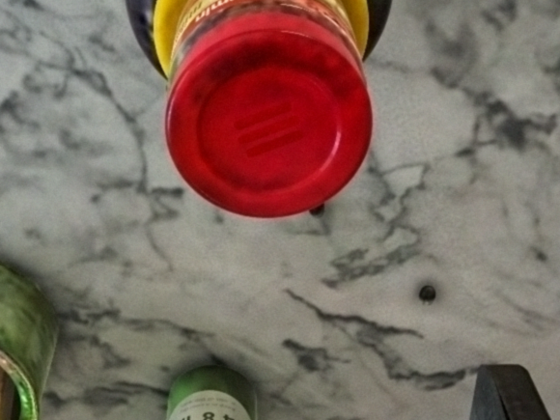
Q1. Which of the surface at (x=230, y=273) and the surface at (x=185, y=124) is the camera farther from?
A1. the surface at (x=230, y=273)

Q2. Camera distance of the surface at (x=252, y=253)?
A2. ~46.3 cm

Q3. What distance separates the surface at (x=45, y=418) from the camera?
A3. ~51.5 cm

